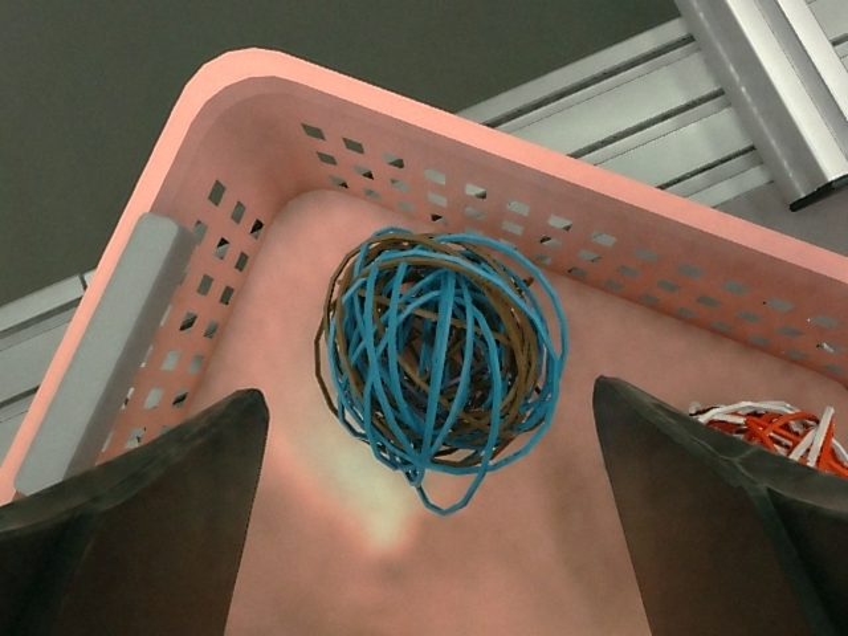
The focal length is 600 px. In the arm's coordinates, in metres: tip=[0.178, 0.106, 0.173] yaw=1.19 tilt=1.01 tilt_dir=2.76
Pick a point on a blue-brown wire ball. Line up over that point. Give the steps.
Blue-brown wire ball: pixel (490, 288)
Spot straight below the gripper: (431, 386)
Error right in the image ≈ 0.021 m
Error up in the image ≈ 0.030 m
Image right, in the arm's axes = (cos(yaw), sin(yaw)) = (cos(1.19), sin(1.19)) = (0.372, 0.928)
Image up, in the arm's axes = (-sin(yaw), cos(yaw)) = (-0.928, 0.372)
Move = error right · image right + error up · image up = 0.021 · (0.372, 0.928) + 0.030 · (-0.928, 0.372) = (-0.020, 0.031) m
Target = tip + move = (0.178, 0.106) + (-0.020, 0.031) = (0.158, 0.137) m
Length of the move = √((-0.020)² + 0.031²) = 0.037 m
Lined up already (within 0.02 m)? 0.037 ≥ 0.02, so no
